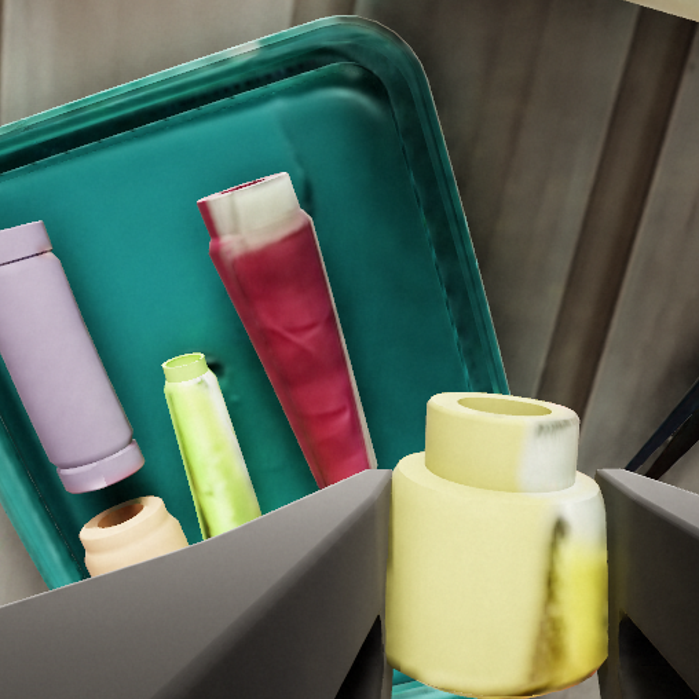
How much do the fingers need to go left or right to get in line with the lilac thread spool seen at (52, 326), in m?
left by 0.067 metres

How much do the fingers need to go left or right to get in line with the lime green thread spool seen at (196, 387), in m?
left by 0.047 metres

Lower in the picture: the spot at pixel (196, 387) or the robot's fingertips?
the robot's fingertips

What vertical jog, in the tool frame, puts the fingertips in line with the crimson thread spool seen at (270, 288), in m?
up by 0.011 metres

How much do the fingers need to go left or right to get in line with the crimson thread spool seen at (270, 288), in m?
left by 0.032 metres

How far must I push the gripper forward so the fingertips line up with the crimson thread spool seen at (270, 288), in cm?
about 4.9 centimetres

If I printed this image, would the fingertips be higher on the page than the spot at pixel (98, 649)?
yes

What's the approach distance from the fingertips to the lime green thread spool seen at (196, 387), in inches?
about 2.2 inches

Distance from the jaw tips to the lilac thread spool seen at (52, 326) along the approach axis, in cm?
about 5.2 centimetres

